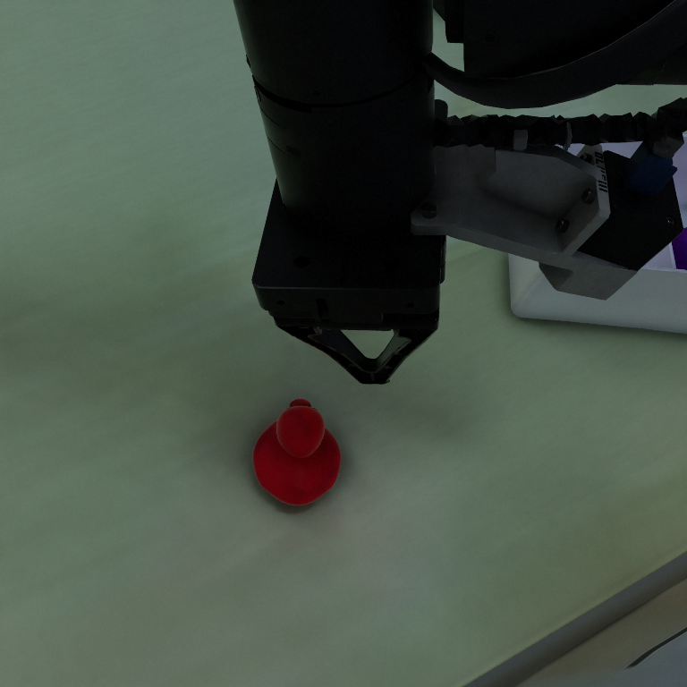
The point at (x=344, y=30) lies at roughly 184 millimeters from the camera.
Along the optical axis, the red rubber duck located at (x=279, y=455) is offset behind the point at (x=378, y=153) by 169 millimeters.
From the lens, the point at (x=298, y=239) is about 252 millimeters away.
